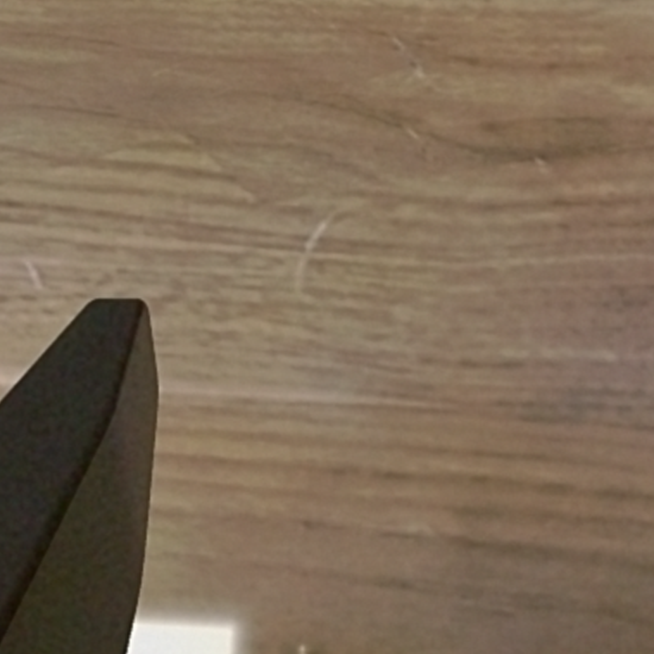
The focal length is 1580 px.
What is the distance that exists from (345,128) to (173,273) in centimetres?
5.8

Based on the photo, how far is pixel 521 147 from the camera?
40.6 centimetres

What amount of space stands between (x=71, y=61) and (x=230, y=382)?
0.095 meters

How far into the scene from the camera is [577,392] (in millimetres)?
396

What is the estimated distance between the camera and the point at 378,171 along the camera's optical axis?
0.407 m

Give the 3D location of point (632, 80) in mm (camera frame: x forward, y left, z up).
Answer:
(407, -80, 64)

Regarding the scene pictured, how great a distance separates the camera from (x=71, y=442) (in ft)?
0.333

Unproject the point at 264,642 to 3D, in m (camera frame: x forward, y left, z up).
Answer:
(0.392, 0.015, -0.076)

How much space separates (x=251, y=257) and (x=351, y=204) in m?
0.029

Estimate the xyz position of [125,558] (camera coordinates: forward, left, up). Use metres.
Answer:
(0.111, 0.014, -0.016)

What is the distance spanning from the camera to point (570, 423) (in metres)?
0.396

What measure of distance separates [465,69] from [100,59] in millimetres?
95

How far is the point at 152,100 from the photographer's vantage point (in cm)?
41.2

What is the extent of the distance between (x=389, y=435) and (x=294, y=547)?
36 mm

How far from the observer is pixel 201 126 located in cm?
41.0

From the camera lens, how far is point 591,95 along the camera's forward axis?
16.02 inches

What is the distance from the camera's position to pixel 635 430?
0.395 m

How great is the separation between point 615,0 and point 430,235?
0.263ft
